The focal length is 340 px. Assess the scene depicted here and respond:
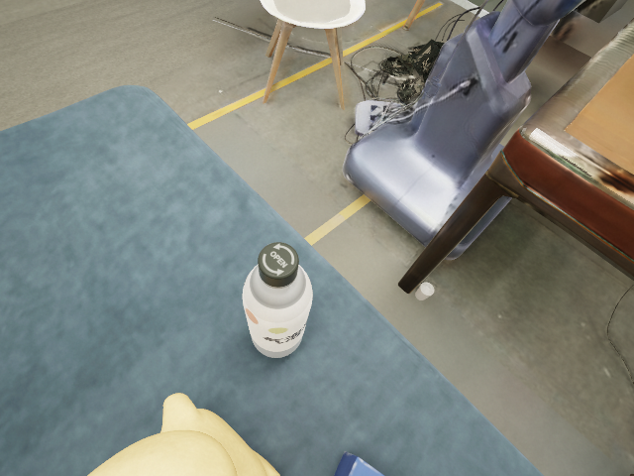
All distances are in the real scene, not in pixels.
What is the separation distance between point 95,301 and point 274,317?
0.913 ft

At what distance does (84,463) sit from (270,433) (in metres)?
0.184

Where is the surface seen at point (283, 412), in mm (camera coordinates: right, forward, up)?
(-37, 382, -194)

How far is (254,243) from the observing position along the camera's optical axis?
48.5cm

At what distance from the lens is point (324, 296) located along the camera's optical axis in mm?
456

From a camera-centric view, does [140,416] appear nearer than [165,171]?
Yes

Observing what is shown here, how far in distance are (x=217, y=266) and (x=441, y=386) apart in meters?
0.321

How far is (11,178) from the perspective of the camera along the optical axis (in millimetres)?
498

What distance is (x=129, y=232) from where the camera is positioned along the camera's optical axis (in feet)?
1.553

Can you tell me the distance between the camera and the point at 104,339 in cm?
40.1

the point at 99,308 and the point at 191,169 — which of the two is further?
the point at 191,169

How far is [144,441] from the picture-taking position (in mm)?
221

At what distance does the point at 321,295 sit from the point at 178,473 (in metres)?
0.281

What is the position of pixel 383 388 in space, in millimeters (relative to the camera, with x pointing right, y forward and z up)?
(79, 406, -178)

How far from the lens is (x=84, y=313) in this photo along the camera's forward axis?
413mm

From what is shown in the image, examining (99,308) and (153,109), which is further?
(153,109)

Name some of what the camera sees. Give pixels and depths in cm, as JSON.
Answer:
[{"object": "bottle", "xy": [286, 311], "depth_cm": 27.6}]

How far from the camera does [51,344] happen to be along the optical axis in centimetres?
39.2
